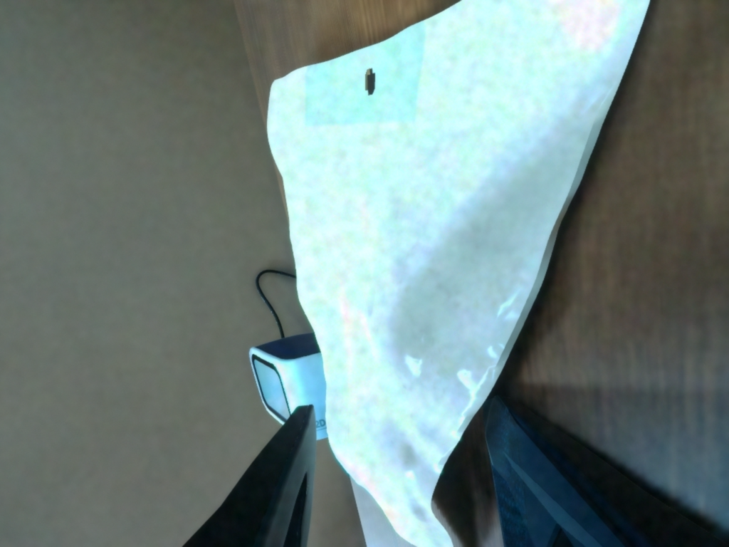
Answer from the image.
<question>Relative to the camera, is the point at (40, 216) nearer than the plastic bag package at (460, 228)?
1) No 2) Yes</question>
<answer>1</answer>
<question>Let me know the depth of the point at (353, 538).
1) 0.556m 2) 1.207m 3) 0.256m</question>
<answer>1</answer>
<question>Tell me the distance from the camera to the point at (260, 39).
1) 0.047m 2) 0.160m 3) 0.293m 4) 0.087m</question>
<answer>3</answer>
<question>distance from camera to the point at (134, 48)?
1) 0.203m 2) 0.665m 3) 0.367m</question>
<answer>3</answer>
<question>At what distance from the camera does the point at (352, 389) appear?
1) 0.044m 2) 0.133m 3) 0.232m 4) 0.076m</question>
<answer>2</answer>
